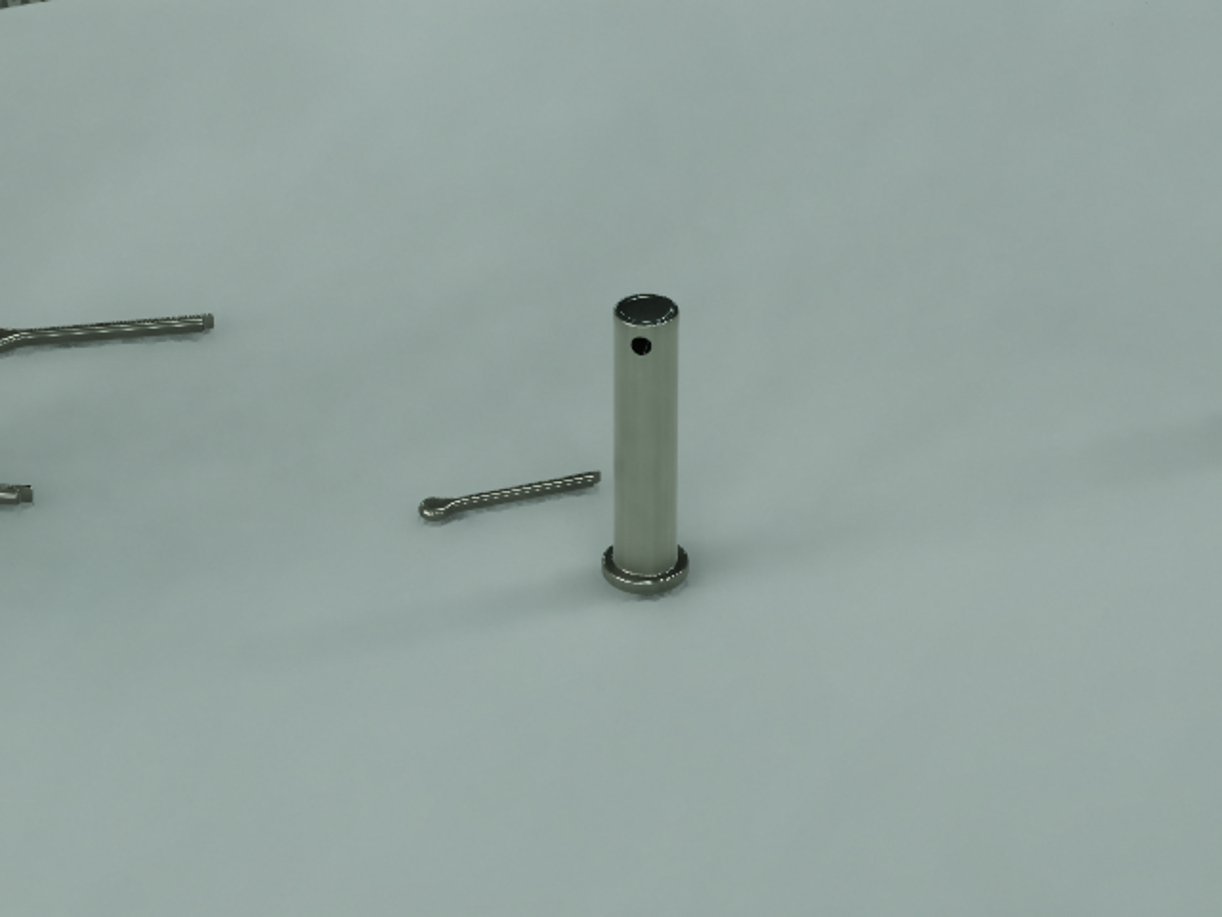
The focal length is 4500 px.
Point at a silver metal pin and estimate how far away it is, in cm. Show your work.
Position in the image: (638, 549)
Endpoints: (645, 294), (645, 594)
Apparent span = 594 − 294 = 300 px
Physical span ≈ 6.6 cm
Distance from the camera = focal length × physical span / apparent span = 4500 × 6.6 / 300 = 99.0 cm
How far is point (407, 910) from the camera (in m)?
0.853
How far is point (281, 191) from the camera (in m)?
1.092
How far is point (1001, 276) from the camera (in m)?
1.056
